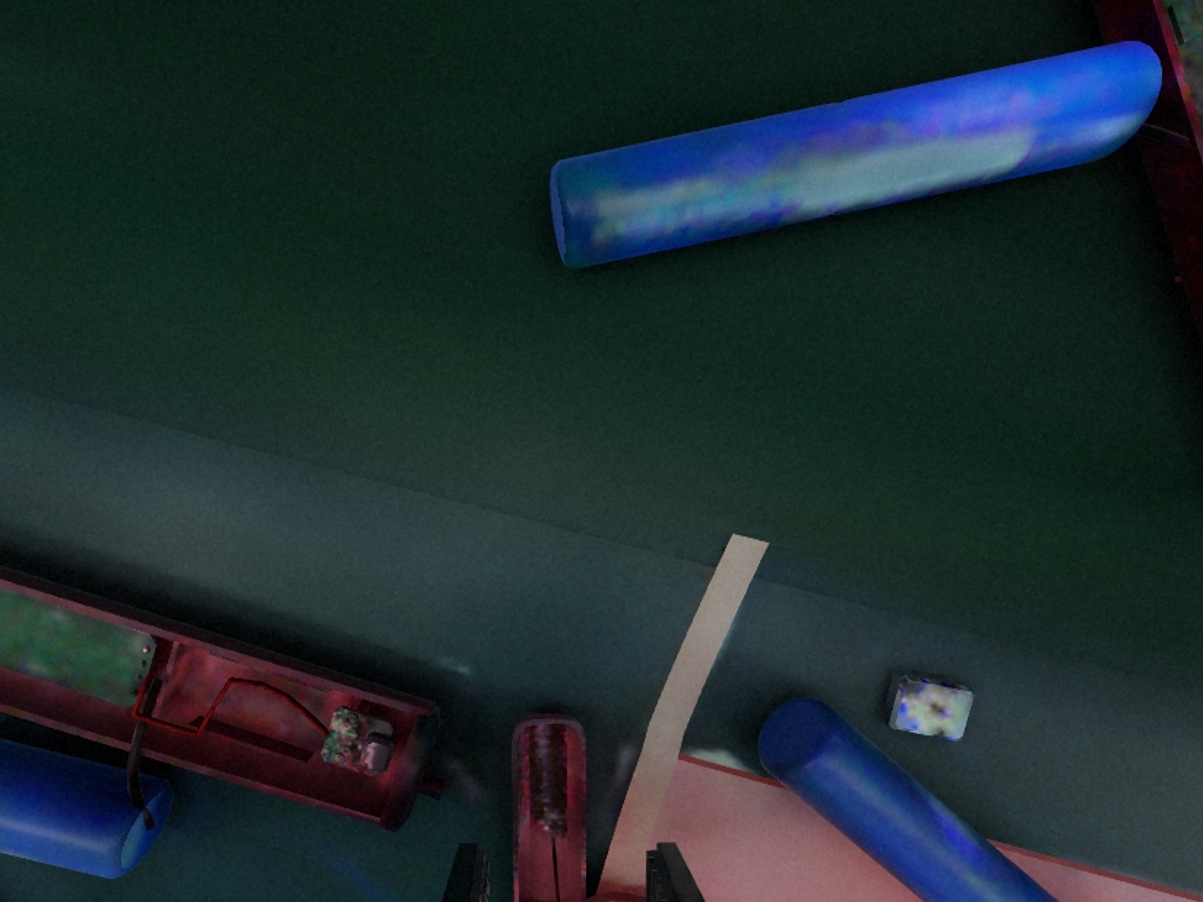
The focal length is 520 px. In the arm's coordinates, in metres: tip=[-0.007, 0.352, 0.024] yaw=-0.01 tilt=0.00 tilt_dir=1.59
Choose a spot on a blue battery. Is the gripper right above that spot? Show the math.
Blue battery: at (975, 117)
Going straight down, the gripper lands at: (560, 814)
Error right in the picture ≈ 0.093 m
Error up in the picture ≈ 0.187 m
Picture right, in the arm's axes = (cos(yaw), sin(yaw)) = (cos(-0.01), sin(-0.01)) = (1.000, -0.010)
Picture up, in the arm's axes = (-sin(yaw), cos(yaw)) = (0.010, 1.000)
Move = error right * picture right + error up * picture up = 0.093 * (1.000, -0.010) + 0.187 * (0.010, 1.000) = (0.095, 0.186) m
New position = tip + move = (-0.007, 0.352) + (0.095, 0.186) = (0.088, 0.538) m
Length of the move = sqrt(0.095^2 + 0.186^2) = 0.209 m
Lined up (within 0.02 m)? 0.209 >= 0.02, so no
